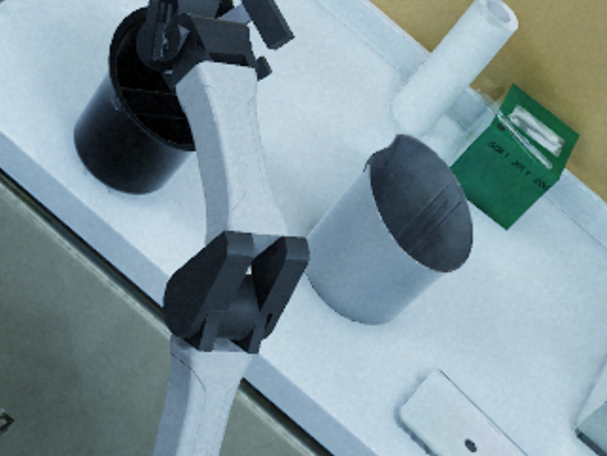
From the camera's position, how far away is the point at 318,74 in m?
2.42

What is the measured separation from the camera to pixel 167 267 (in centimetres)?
207.3

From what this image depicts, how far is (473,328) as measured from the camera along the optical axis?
228.7cm

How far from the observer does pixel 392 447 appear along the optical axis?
209.4cm

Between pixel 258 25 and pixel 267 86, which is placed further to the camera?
pixel 267 86

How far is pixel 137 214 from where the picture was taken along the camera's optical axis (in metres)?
2.10

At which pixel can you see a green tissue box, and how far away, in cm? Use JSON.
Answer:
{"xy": [498, 171], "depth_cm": 238.6}

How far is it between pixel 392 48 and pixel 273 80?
0.22 meters

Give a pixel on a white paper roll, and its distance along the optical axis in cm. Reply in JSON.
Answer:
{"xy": [415, 110], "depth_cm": 242.0}

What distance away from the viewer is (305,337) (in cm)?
212.3

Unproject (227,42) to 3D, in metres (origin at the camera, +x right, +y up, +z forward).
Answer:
(-0.072, 0.177, 1.747)

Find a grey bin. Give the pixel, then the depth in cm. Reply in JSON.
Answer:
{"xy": [360, 250], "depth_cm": 210.7}

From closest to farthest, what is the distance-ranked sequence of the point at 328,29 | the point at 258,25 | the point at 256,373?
the point at 258,25
the point at 256,373
the point at 328,29

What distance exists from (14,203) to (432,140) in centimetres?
61.2

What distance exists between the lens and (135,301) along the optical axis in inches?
84.72

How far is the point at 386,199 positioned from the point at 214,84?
1.845ft

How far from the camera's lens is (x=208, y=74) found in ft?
5.62

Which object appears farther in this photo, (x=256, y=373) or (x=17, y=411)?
(x=17, y=411)

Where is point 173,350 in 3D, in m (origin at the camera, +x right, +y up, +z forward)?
(-0.122, -0.115, 1.717)

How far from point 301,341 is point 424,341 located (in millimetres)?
184
